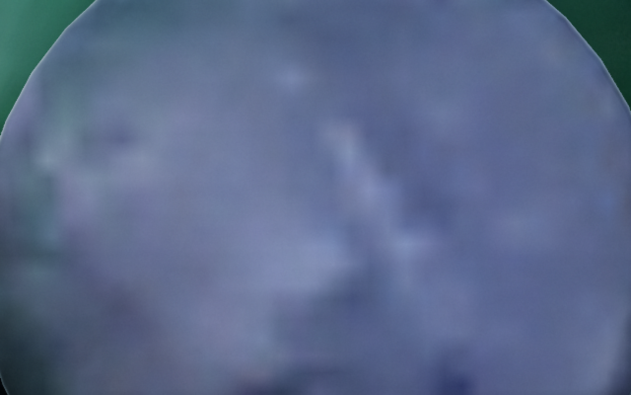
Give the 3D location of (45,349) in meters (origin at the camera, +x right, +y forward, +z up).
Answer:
(-0.024, 0.046, -0.013)

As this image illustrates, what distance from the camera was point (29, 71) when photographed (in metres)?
0.09

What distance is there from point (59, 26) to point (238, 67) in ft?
0.21

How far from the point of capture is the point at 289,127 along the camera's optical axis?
0.04 metres

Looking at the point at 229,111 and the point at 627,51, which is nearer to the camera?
the point at 229,111

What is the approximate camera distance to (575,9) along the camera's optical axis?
3.63 inches

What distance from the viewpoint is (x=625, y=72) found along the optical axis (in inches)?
3.67

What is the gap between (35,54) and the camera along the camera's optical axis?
9.2 centimetres

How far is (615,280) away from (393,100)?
0.03 m

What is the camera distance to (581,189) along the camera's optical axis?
46mm

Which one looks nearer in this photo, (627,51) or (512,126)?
(512,126)

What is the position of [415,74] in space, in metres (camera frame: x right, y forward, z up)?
(0.009, 0.045, 0.011)

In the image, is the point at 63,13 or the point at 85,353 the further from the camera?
the point at 63,13

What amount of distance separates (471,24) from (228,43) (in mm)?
21

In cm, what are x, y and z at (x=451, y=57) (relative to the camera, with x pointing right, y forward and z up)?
(1.2, 4.5, 1.2)

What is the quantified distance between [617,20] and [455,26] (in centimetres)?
6.5

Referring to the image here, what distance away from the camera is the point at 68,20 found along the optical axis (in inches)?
3.62

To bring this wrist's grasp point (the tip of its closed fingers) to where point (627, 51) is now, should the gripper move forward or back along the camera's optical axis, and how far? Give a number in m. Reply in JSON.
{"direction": "forward", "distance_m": 0.020}

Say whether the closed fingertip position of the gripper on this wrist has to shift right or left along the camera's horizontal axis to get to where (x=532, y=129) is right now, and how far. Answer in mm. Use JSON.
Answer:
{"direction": "right", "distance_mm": 19}

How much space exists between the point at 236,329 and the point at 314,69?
0.02 meters

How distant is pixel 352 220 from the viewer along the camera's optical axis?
0.05 m

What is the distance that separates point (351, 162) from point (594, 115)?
0.02 metres

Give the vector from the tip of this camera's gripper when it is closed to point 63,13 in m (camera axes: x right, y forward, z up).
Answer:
(-0.044, 0.019, 0.038)

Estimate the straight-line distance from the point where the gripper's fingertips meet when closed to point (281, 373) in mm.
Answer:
28

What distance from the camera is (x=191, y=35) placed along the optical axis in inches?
1.76
